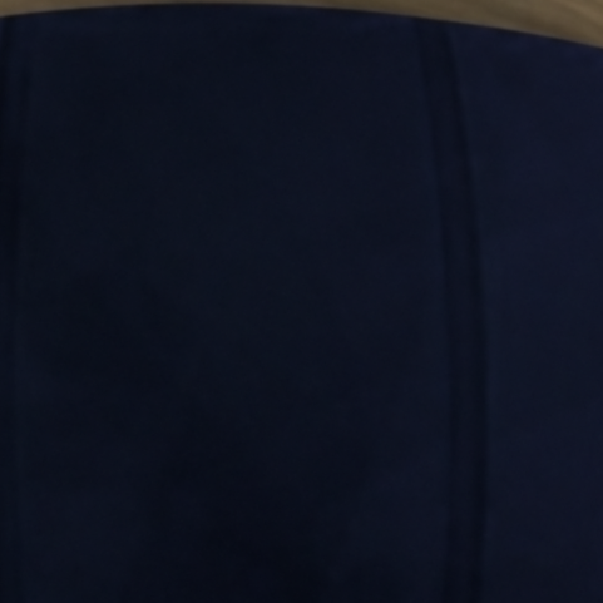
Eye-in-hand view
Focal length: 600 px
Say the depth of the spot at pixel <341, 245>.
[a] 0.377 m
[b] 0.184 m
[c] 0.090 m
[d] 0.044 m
c
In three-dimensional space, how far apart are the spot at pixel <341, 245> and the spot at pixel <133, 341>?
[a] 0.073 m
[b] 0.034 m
b
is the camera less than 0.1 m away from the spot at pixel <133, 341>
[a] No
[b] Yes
b
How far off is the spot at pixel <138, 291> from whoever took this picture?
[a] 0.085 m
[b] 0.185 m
a
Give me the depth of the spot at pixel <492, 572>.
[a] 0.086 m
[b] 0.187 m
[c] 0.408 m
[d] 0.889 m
a
